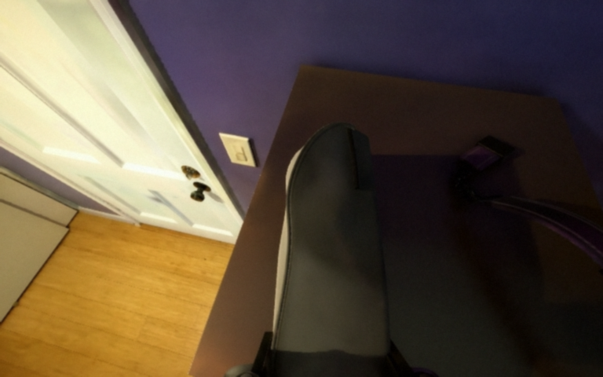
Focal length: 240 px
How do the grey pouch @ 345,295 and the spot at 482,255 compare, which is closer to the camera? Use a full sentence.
Comparing the grey pouch @ 345,295 with the spot at 482,255, the nearer to the camera is the grey pouch @ 345,295.
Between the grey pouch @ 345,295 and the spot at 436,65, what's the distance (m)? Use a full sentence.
The actual distance between the grey pouch @ 345,295 and the spot at 436,65 is close to 0.380 m.
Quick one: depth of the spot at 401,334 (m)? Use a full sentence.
The spot at 401,334 appears at a camera distance of 0.203 m.
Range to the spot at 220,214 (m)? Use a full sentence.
The distance between the lens and the spot at 220,214 is 1.208 m.
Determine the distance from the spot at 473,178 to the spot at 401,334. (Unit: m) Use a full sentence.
Going straight from the spot at 473,178 to the spot at 401,334 covers 0.189 m.
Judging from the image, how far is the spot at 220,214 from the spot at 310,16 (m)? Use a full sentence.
Taking depth into account, the spot at 220,214 and the spot at 310,16 are 1.034 m apart.
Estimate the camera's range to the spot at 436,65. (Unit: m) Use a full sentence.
The scene depth at the spot at 436,65 is 0.358 m.
